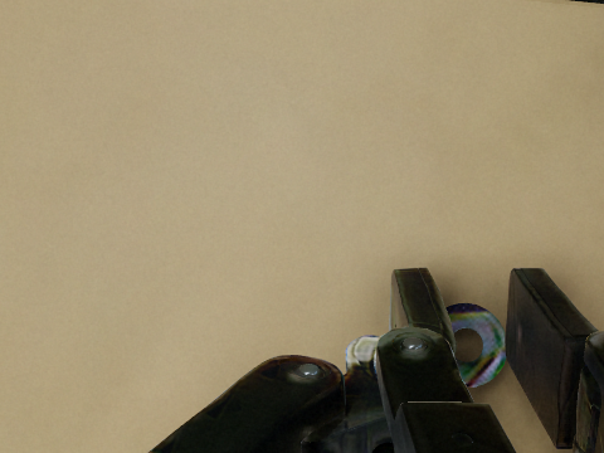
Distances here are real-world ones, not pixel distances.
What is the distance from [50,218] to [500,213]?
10.8 cm

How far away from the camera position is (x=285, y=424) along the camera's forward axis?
108mm

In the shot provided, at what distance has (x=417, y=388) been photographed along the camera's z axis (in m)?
0.114

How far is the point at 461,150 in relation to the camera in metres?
0.185

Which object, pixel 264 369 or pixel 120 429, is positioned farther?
pixel 120 429

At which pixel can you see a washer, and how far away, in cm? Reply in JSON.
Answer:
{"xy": [473, 320], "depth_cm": 17.2}

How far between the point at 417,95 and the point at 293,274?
0.054 m

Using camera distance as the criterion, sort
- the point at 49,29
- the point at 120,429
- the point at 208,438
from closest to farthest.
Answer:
the point at 208,438 < the point at 120,429 < the point at 49,29

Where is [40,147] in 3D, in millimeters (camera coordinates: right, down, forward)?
(-65, -20, 193)

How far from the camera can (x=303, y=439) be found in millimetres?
117

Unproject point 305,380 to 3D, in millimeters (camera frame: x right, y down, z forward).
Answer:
(0, 24, 118)

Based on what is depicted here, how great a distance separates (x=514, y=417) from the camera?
0.170 meters

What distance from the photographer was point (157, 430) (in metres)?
0.175

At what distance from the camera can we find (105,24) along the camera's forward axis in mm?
201

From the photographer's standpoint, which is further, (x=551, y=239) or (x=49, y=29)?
(x=49, y=29)

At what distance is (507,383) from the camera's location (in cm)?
17.2

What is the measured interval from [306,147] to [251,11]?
1.57 inches

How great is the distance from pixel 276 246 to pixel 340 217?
0.055 ft
